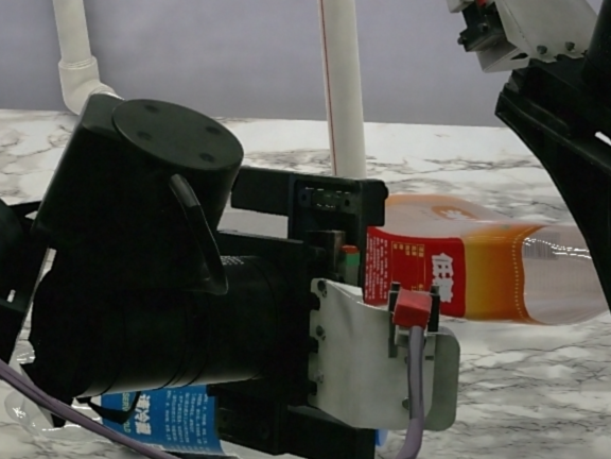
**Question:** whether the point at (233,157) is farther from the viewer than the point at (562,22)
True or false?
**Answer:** False.

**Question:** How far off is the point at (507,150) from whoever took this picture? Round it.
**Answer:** Roughly 58 inches.

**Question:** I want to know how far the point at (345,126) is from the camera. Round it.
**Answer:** Roughly 50 inches.

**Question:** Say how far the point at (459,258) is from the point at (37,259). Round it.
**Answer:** Roughly 10 inches.

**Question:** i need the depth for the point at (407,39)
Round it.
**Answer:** Roughly 60 inches.

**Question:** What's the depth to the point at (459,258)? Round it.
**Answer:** Roughly 36 inches.

